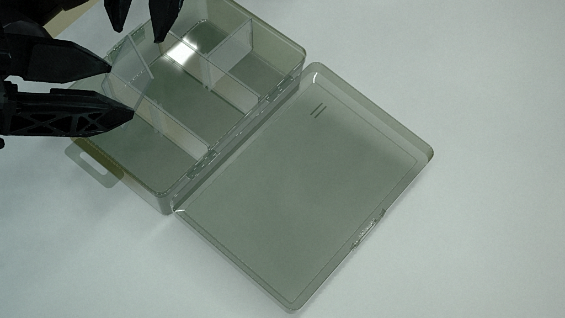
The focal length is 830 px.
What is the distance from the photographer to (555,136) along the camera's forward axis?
63.9 centimetres

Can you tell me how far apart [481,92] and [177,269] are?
27.8cm

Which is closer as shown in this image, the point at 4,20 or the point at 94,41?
the point at 94,41

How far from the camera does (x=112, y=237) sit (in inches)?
23.49

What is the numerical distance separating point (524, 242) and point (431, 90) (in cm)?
14.3

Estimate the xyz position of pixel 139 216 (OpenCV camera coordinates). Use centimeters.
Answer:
(-10.5, 4.2, 60.5)

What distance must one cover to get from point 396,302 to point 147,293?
6.83 inches

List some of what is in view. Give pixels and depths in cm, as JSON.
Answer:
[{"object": "long clear divider", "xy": [161, 125], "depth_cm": 62.5}]

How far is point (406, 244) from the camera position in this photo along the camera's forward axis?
59.4cm

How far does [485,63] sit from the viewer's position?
674mm

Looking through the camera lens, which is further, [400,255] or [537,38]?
[537,38]

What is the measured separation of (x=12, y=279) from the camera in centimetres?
58.1

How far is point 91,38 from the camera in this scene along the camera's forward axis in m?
0.69

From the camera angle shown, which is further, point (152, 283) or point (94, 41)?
point (94, 41)

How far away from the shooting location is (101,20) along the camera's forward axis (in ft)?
2.28

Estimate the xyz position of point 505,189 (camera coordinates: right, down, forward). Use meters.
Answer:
(0.167, 0.022, 0.616)

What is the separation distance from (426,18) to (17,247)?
376mm

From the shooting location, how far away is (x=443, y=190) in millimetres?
616
